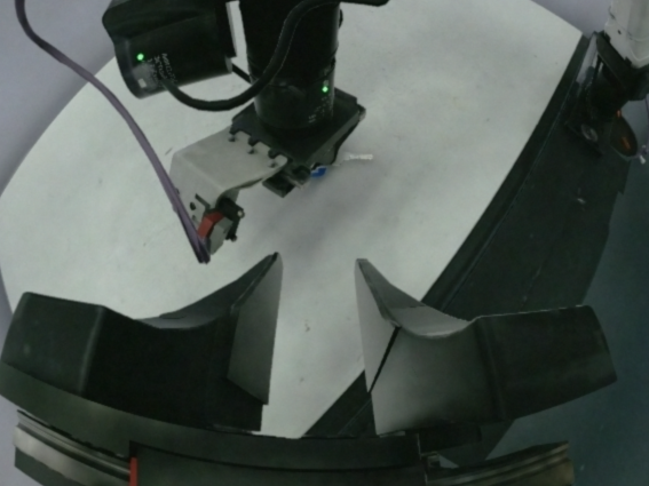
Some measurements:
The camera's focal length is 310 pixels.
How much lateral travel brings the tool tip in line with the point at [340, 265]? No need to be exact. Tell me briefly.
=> Looks like 1 centimeter right.
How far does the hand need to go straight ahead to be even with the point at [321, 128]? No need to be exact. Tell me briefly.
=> 11 centimeters along the approach axis.
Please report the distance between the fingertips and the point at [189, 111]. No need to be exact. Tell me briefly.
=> The fingertips are 35 centimeters from the point at [189, 111].
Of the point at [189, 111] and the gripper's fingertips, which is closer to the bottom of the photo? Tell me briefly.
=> The gripper's fingertips are closer to the bottom edge than the point at [189, 111].
